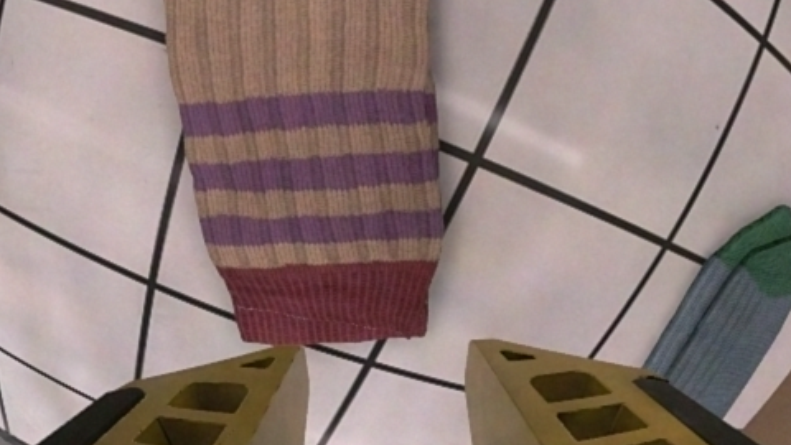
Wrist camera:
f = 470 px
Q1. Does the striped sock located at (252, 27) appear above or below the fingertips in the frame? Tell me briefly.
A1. The striped sock located at (252, 27) appears above the fingertips in the frame.

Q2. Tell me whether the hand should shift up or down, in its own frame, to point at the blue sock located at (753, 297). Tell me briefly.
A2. It's down in the gripper's frame.

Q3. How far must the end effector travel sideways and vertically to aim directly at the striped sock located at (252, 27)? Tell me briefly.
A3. The move is 40 mm left and 62 mm up.

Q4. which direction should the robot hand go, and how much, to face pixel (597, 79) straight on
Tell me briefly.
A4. Translate 78 mm right and 45 mm up.

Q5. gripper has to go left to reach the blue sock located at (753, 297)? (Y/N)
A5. N

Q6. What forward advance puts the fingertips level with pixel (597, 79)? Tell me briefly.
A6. About 84 mm.

